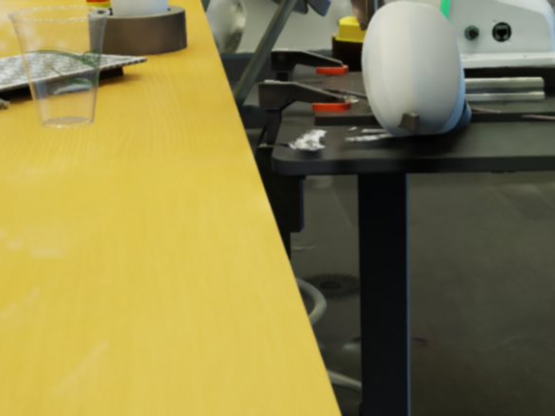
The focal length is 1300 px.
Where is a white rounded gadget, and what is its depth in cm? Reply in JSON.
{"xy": [404, 83], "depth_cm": 128.6}
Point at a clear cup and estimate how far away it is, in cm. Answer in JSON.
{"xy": [68, 99], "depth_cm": 123.5}
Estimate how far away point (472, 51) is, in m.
1.548
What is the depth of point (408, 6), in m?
1.319
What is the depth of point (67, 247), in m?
0.909
